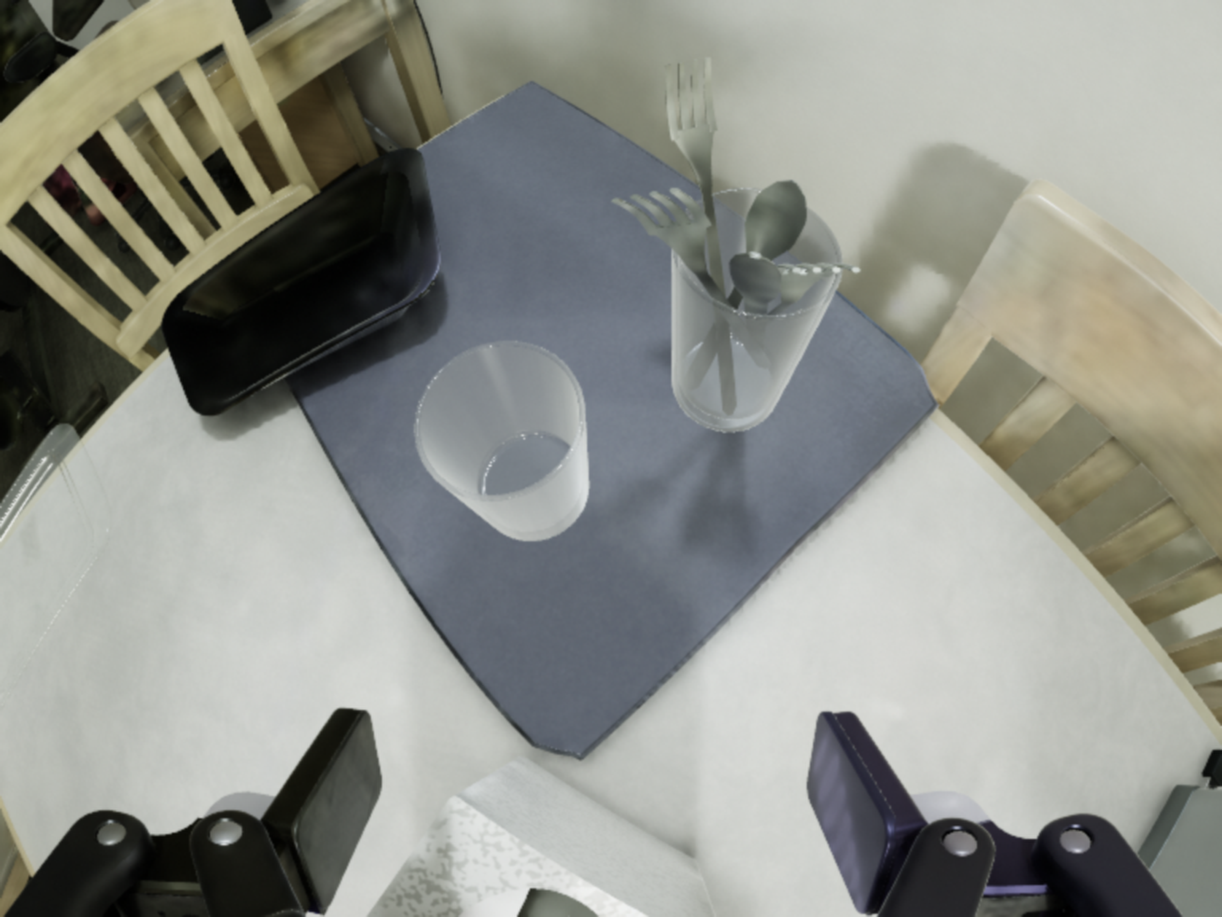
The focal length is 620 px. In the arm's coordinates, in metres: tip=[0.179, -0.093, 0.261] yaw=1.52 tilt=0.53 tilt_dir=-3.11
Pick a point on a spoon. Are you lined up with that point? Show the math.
Spoon: at (769, 238)
Spot straight below the gripper: (622, 701)
Error right in the picture: about 0.076 m
Error up in the picture: about 0.207 m
Picture right, in the arm's axes = (cos(yaw), sin(yaw)) = (cos(1.52), sin(1.52)) = (0.051, 0.999)
Picture up, in the arm's axes = (-sin(yaw), cos(yaw)) = (-0.999, 0.051)
Move = error right * picture right + error up * picture up = 0.076 * (0.051, 0.999) + 0.207 * (-0.999, 0.051) = (-0.203, 0.086) m
New position = tip + move = (0.179, -0.093) + (-0.203, 0.086) = (-0.024, -0.007) m
Length of the move = sqrt((-0.203)^2 + 0.086^2) = 0.220 m
Lined up (within 0.02 m)? 0.220 >= 0.02, so no
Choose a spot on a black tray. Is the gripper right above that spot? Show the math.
Black tray: at (349, 230)
Spot straight below the gripper: (622, 701)
Error right in the picture: about -0.198 m
Error up in the picture: about 0.313 m
Picture right, in the arm's axes = (cos(yaw), sin(yaw)) = (cos(1.52), sin(1.52)) = (0.051, 0.999)
Picture up, in the arm's axes = (-sin(yaw), cos(yaw)) = (-0.999, 0.051)
Move = error right * picture right + error up * picture up = -0.198 * (0.051, 0.999) + 0.313 * (-0.999, 0.051) = (-0.323, -0.182) m
New position = tip + move = (0.179, -0.093) + (-0.323, -0.182) = (-0.144, -0.275) m
Length of the move = sqrt((-0.323)^2 + (-0.182)^2) = 0.371 m
Lined up (within 0.02 m)? 0.371 >= 0.02, so no
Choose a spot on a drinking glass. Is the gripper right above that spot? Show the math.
Drinking glass: at (506, 432)
Spot straight below the gripper: (622, 701)
Error right in the picture: about -0.063 m
Error up in the picture: about 0.146 m
Picture right, in the arm's axes = (cos(yaw), sin(yaw)) = (cos(1.52), sin(1.52)) = (0.051, 0.999)
Picture up, in the arm's axes = (-sin(yaw), cos(yaw)) = (-0.999, 0.051)
Move = error right * picture right + error up * picture up = -0.063 * (0.051, 0.999) + 0.146 * (-0.999, 0.051) = (-0.149, -0.055) m
New position = tip + move = (0.179, -0.093) + (-0.149, -0.055) = (0.030, -0.148) m
Length of the move = sqrt((-0.149)^2 + (-0.055)^2) = 0.159 m
Lined up (within 0.02 m)? 0.159 >= 0.02, so no
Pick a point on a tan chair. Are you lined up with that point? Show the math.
Tan chair: at (1114, 319)
Spot straight below the gripper: (622, 701)
Error right in the picture: about 0.282 m
Error up in the picture: about 0.176 m
Picture right, in the arm's axes = (cos(yaw), sin(yaw)) = (cos(1.52), sin(1.52)) = (0.051, 0.999)
Picture up, in the arm's axes = (-sin(yaw), cos(yaw)) = (-0.999, 0.051)
Move = error right * picture right + error up * picture up = 0.282 * (0.051, 0.999) + 0.176 * (-0.999, 0.051) = (-0.161, 0.291) m
New position = tip + move = (0.179, -0.093) + (-0.161, 0.291) = (0.018, 0.198) m
Length of the move = sqrt((-0.161)^2 + 0.291^2) = 0.333 m
Lined up (within 0.02 m)? 0.333 >= 0.02, so no
